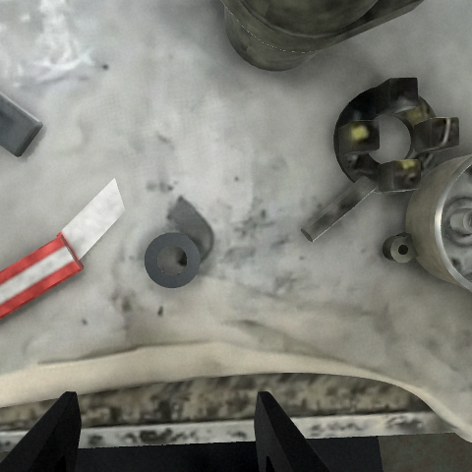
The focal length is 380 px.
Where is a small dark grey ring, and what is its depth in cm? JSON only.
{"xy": [195, 260], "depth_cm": 17.6}
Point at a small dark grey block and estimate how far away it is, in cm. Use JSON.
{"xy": [18, 121], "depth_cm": 18.0}
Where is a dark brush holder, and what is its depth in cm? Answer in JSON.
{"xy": [418, 162], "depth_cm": 17.8}
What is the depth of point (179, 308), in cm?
19.4
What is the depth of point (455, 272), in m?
0.168
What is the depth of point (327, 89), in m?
0.192
